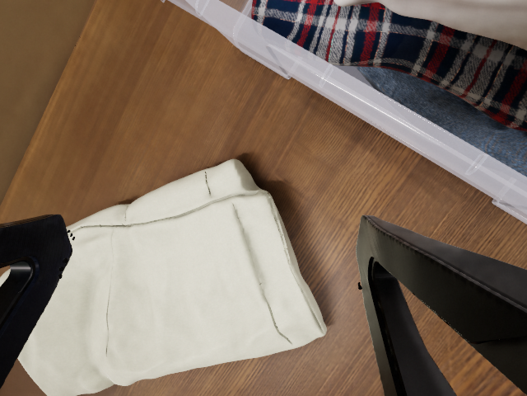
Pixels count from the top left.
Prompt: If the gripper moves 6 cm in the direction it points, is it still short of the clear plastic container at (296, 63), or not?
Response: yes

Prompt: Measure how far point (18, 8) is from the gripper's fingertips. Use centimetres.
Response: 34.8

Prompt: Would the gripper have to move left or right to meet the clear plastic container at (296, 63)?
Response: right

Prompt: left/right distance from the fingertips to point (508, 96)
Use centimetres. Positive means right.
Response: 13.4

Prompt: What's the depth of point (508, 96) in this frame? Use centimetres.
Response: 14.4

